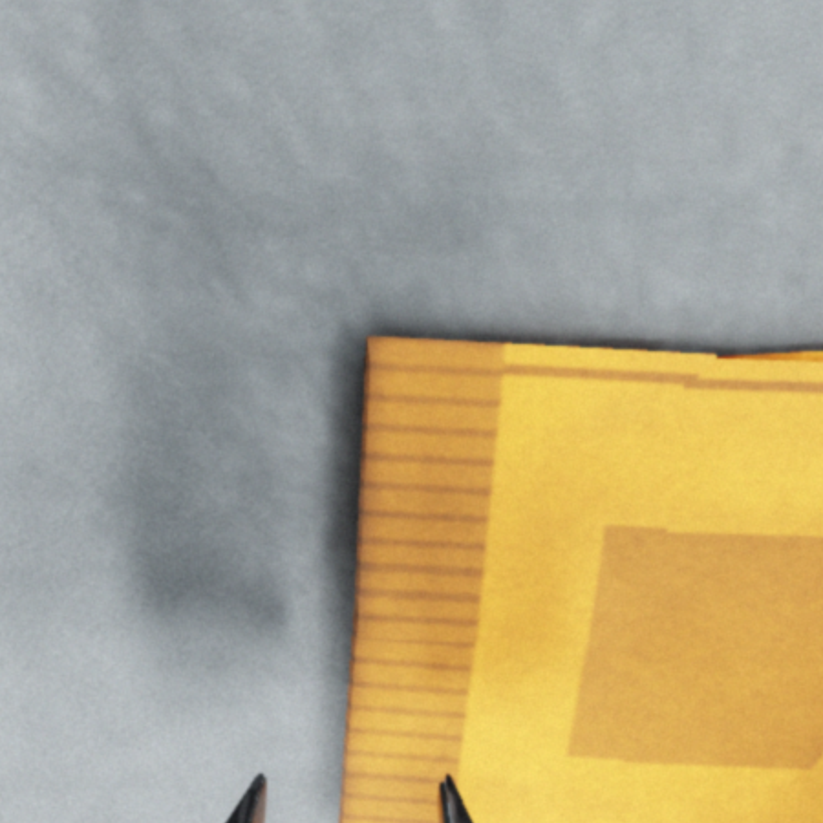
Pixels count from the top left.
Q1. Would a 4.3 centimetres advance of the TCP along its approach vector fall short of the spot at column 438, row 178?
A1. yes

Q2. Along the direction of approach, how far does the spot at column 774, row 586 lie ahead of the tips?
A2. 3 centimetres or so.

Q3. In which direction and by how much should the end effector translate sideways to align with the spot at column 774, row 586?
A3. That's 10 centimetres to the right.

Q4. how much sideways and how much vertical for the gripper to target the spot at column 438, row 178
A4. Shift it 2 centimetres to the right and 13 centimetres up.

